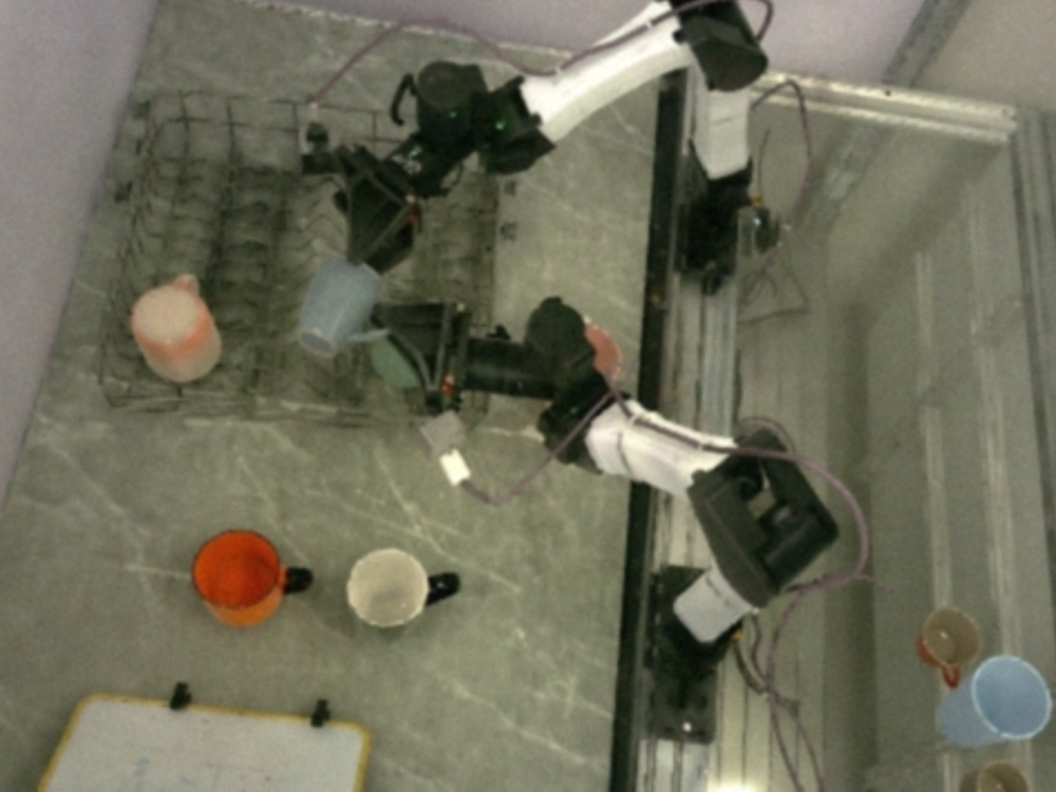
**Question:** Teleop here, how wide is the orange cup located at x=251, y=569 so I can set the jaws? Round it.
**Answer:** Roughly 0.1 m.

**Question:** what depth is the orange cup located at x=251, y=569 at
Round it.
**Answer:** Roughly 1.4 m.

**Question:** Between the dark wire dish rack located at x=151, y=148 and the blue-grey cup located at x=330, y=303, which is at greater depth?
**Answer:** The dark wire dish rack.

